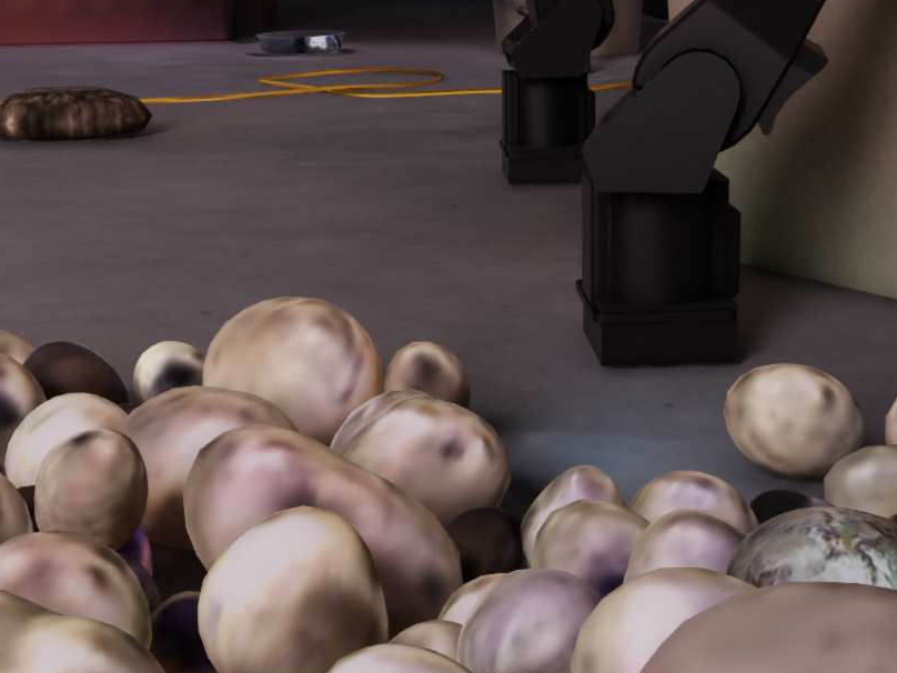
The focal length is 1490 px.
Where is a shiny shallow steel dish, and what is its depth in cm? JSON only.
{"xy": [276, 39], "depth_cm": 224.8}
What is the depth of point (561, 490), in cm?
45.4
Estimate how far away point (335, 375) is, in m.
0.536
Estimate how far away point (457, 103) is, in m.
1.615
